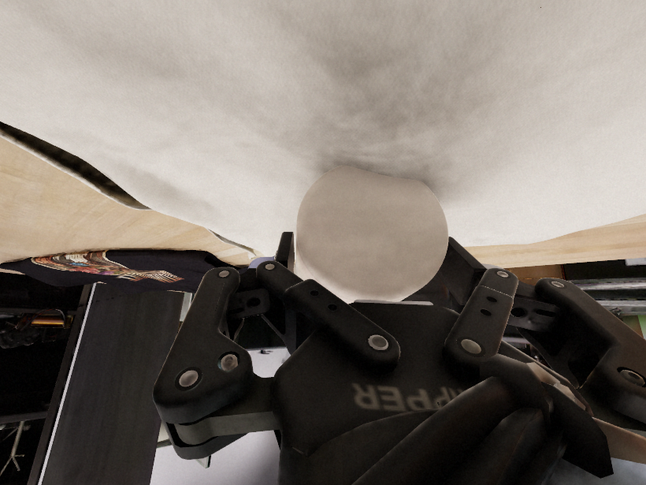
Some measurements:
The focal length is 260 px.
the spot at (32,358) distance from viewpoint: 45.7 inches
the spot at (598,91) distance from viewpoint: 4.5 inches
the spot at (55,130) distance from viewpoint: 4.9 inches
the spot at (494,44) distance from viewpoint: 3.3 inches
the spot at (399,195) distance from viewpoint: 5.8 inches
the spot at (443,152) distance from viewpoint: 5.2 inches
